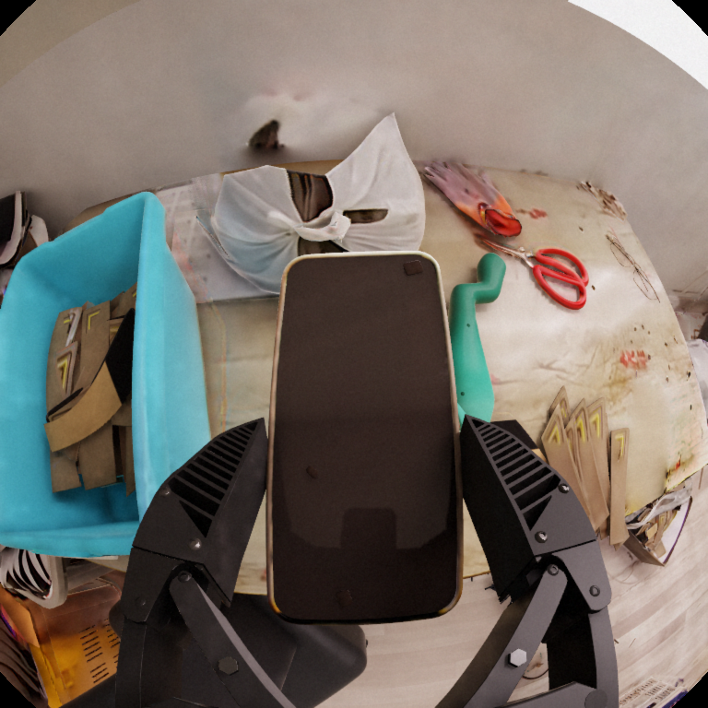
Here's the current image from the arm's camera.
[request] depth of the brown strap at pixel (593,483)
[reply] ~11.7 inches
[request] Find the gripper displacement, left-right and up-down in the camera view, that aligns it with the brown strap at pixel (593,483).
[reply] right by 11.1 inches; down by 7.3 inches
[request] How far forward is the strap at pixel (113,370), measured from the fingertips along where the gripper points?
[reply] ~4.3 inches
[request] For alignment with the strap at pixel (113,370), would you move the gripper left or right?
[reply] left
